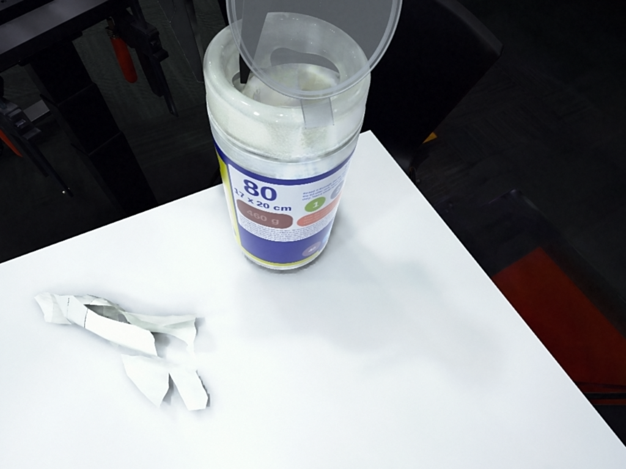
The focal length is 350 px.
Q: How much distance separates the camera from the point at (2, 306), in cm?
A: 34.8cm
Q: Let me check the distance from the point at (436, 146) to the wipes bottle at (294, 200). Measure in cm.
A: 141.9cm
Q: Tell me how far into the scene the white tissue at (93, 316) sits, measured from the camera. Measure in cm.
A: 32.2cm
Q: depth of the wipes bottle at (294, 200)
Measure in cm.
A: 25.9cm
Q: Give the depth of the point at (178, 184) relative to the camera. Measure in cm.
A: 129.8cm
Q: Could you check if the point at (173, 64) is closer to the camera than 200cm? Write 1 for yes and 0 for no.
A: 1
Q: Find the distance between the point at (328, 456) and the camera. Measure in cm.
A: 31.6cm
Q: Guess how far the point at (48, 68) is from the lens. Measure in cm.
A: 51.3cm
